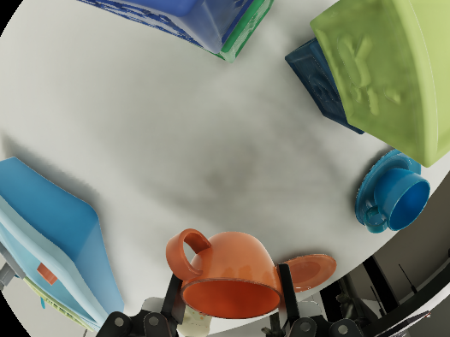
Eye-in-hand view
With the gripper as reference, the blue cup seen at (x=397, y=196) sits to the right.
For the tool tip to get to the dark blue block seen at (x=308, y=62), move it 1.7 inches right, 4.8 inches up and 1.2 inches forward.
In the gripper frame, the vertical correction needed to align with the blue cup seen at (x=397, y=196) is 1.3 inches up.
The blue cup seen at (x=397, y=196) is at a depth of 4.7 inches.
